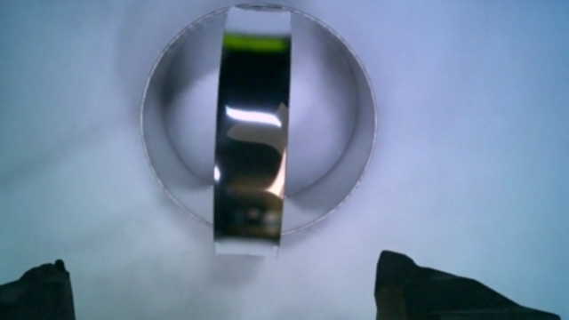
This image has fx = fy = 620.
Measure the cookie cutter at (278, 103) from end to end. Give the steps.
True span ≈ 6.7 cm
Edge pixels: (167, 194), (350, 45)
Apparent span = √((350 − 167)² + (194 − 45)²) = 236 px
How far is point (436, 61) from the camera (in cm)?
20.0
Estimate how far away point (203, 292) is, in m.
0.216
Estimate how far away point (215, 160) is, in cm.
12.4
